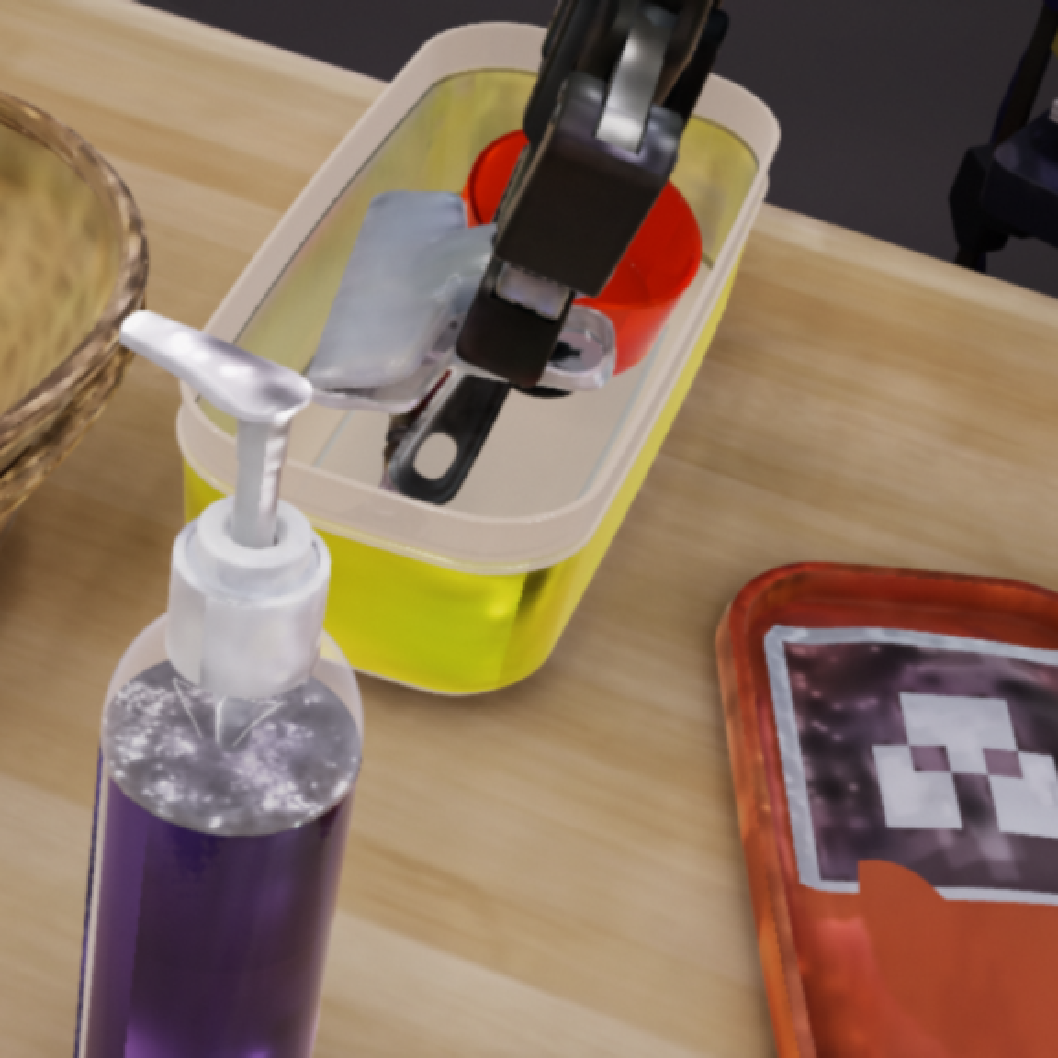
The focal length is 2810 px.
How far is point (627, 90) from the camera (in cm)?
60.3
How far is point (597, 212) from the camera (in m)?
0.613
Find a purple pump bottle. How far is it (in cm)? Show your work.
Location: (208, 965)
Edges: (92, 832), (345, 853)
Apparent size = √((345 - 92)² + (853 - 832)²) = 254 px
Actual size ≈ 4.7 cm
Depth = focal length × actual size / apparent size = 2810 × 4.7 / 254 = 52.0 cm
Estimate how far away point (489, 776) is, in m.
0.701
